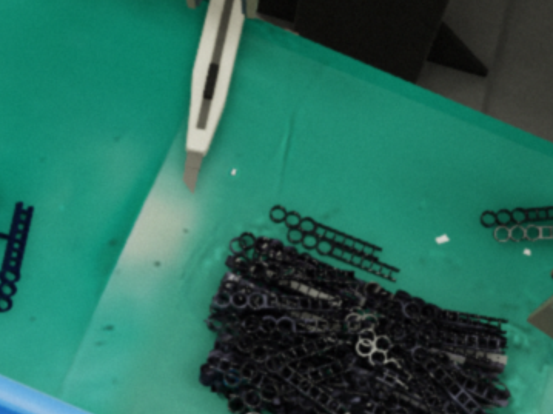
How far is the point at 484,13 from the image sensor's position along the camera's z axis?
4.711 feet

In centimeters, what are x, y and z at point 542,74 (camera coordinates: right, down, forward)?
(25.9, -12.9, 142.9)

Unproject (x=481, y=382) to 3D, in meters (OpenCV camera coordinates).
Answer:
(0.111, 0.096, 0.801)

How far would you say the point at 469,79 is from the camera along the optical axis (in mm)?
1410

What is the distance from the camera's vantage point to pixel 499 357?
2.730ft

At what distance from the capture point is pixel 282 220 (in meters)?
0.87

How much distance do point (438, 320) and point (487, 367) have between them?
40 millimetres

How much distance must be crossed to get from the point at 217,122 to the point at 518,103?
1.967 feet

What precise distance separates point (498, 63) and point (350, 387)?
0.68 m

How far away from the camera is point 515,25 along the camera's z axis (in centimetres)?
144.5

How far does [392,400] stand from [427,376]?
0.03 meters

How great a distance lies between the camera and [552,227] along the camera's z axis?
2.856ft

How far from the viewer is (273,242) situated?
85.7 cm

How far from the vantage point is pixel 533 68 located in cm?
143.1
